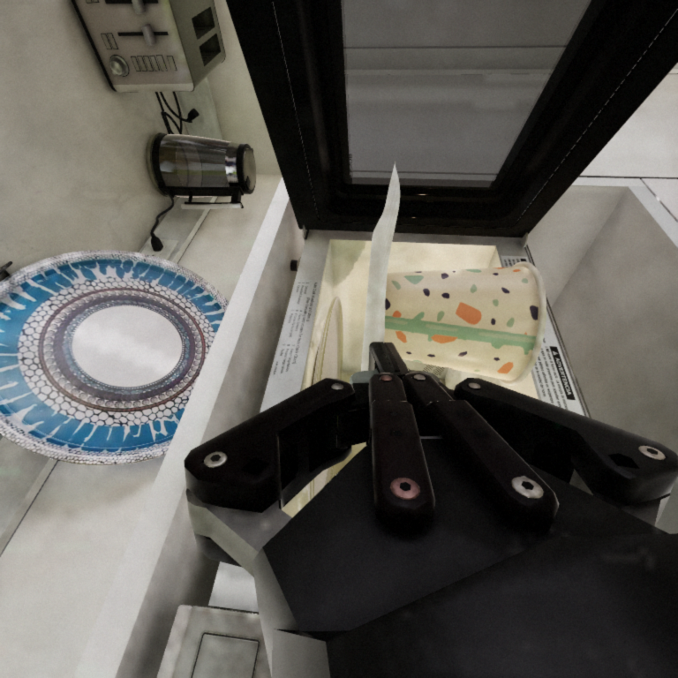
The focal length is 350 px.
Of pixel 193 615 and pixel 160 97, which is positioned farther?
pixel 160 97

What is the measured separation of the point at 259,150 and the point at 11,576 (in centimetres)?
118.2

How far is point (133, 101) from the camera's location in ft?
2.86

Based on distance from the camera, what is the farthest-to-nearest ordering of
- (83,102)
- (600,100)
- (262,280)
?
1. (83,102)
2. (262,280)
3. (600,100)

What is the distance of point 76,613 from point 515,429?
2.078 ft

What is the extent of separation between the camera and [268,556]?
0.06 m

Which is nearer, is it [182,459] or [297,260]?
[182,459]

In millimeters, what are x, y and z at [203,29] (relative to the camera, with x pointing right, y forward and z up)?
(-315, 817, 719)

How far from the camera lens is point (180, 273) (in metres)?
0.76

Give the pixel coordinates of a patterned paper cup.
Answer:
(422, 322)

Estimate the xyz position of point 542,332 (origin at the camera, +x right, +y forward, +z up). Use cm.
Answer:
(12.8, 22.0, 0.4)

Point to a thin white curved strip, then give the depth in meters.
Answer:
(373,310), 0.198 meters

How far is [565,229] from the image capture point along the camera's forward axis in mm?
446

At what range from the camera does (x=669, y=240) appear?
33.7cm

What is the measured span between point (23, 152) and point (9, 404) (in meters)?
0.44

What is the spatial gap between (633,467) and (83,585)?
662 mm

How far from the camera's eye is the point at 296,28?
8.18 inches

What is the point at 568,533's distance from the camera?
0.07m

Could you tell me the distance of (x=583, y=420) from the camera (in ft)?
0.34
